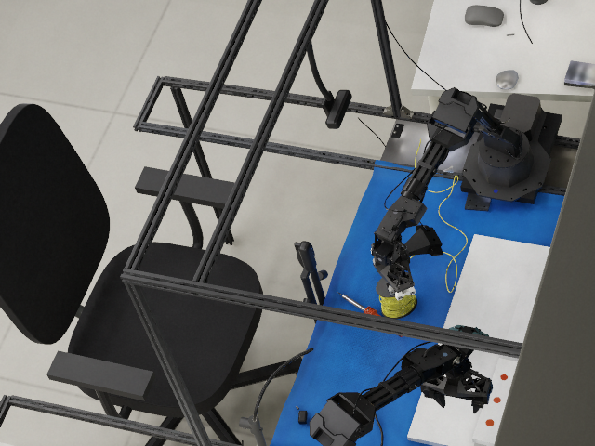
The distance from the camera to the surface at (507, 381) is four hundred twelve centimetres.
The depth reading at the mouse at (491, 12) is four hundred eighty centimetres.
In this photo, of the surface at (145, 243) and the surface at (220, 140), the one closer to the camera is the surface at (145, 243).
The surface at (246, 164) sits three hundred thirty-five centimetres from the camera.
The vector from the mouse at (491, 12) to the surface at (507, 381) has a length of one hundred fourteen centimetres.
